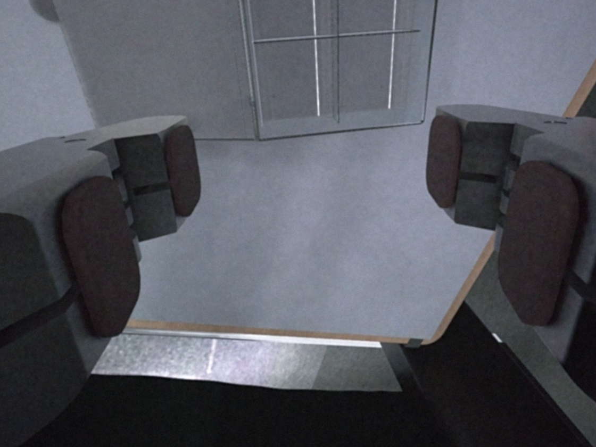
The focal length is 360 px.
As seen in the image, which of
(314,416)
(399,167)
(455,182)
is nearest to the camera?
(455,182)

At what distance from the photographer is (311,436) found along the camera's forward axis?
1.315 metres

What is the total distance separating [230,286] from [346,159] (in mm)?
169

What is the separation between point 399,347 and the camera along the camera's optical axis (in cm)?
57.8

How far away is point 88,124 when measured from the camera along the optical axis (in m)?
0.266

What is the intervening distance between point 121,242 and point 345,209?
27.8 cm

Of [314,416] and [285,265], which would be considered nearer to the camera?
[285,265]

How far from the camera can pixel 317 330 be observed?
41.8 cm

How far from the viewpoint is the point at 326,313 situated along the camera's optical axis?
407 mm

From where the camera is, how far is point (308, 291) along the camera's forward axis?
386 millimetres

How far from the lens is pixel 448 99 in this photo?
0.997ft

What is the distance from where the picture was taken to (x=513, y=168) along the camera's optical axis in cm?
9.4

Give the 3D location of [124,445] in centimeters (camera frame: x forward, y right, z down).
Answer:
(107.3, -50.4, 64.3)

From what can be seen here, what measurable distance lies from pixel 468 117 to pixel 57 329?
117 mm

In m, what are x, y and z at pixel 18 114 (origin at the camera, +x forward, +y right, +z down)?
(0.255, -0.195, -0.077)

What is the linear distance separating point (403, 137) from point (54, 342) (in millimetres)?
303

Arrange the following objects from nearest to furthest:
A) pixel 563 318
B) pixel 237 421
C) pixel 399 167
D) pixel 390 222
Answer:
pixel 563 318 → pixel 399 167 → pixel 390 222 → pixel 237 421

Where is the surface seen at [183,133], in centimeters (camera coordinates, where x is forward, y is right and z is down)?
(12.7, -4.0, -3.1)

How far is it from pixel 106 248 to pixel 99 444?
1.297 metres

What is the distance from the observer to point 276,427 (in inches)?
51.65

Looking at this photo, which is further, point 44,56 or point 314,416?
point 314,416

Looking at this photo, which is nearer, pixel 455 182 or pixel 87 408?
pixel 455 182

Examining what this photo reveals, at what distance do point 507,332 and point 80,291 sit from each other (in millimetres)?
1829
